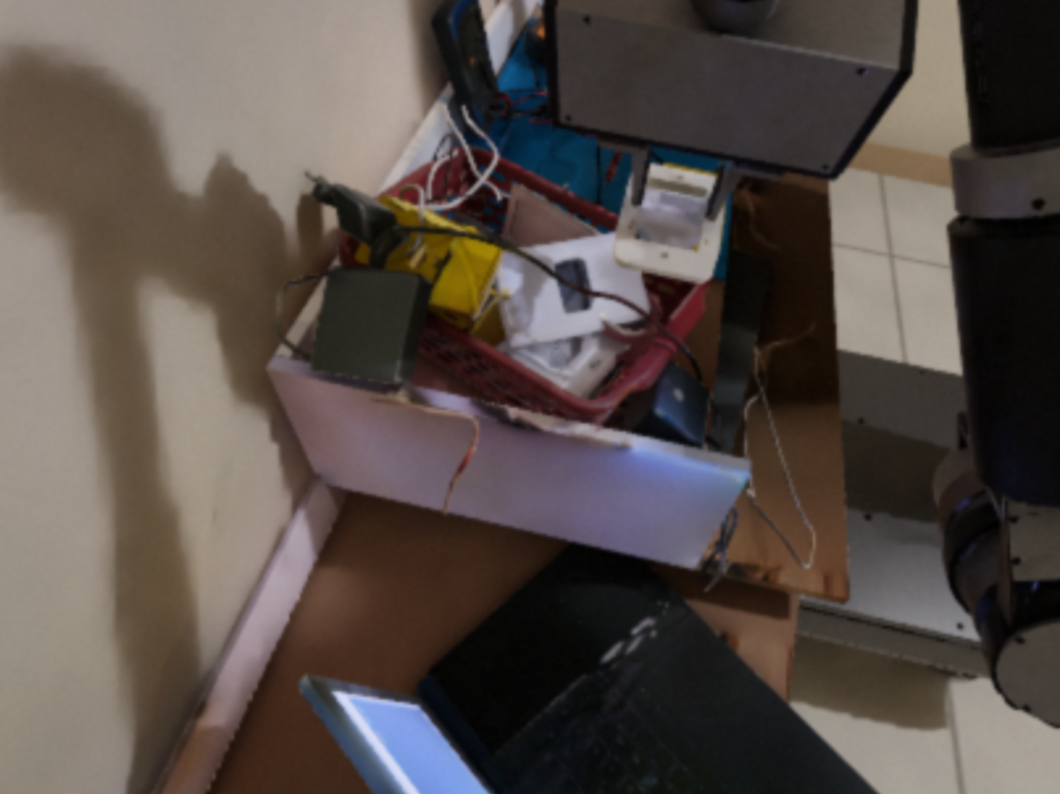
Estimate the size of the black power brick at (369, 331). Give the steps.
True span ≈ 7.7 cm
Endpoints: (360, 378), (382, 268)
Apparent span = √((382 - 360)² + (378 - 268)²) = 112 px
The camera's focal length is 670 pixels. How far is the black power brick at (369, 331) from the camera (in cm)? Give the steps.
Distance = focal length × true span / apparent span = 670 × 7.7 / 112 = 46.1 cm
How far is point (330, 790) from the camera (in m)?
0.517
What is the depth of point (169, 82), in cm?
33.4
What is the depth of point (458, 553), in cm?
64.1
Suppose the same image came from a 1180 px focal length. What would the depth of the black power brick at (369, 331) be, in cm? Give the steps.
Distance = focal length × true span / apparent span = 1180 × 7.7 / 112 = 81.1 cm
